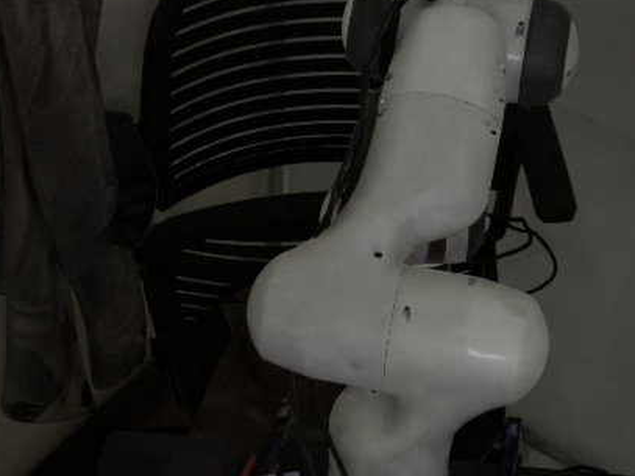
Pixel [409, 63] to the black chair at [139, 145], how far? Report lengths in m. A rough figure will do. Number only. -> 0.8
how far away is the black chair at [139, 145] from the camera in this shot
Report lengths in m. A rough figure will do. Number only. -> 2.4
What's the range from the camera to pixel [89, 219]? Report lengths in m. A rough figure will do. Number only. -> 2.4
Depth check: is pixel [409, 63] in front of pixel [300, 44] from the camera's point of view? Write 1 for yes and 0 for no. -> 1
please estimate depth for pixel [230, 422]
Report lengths in m. A rough figure will do. Number only. -> 2.4
Depth reading at pixel [103, 31]? Report lengths in m. A rough figure will do. Number only. -> 2.5
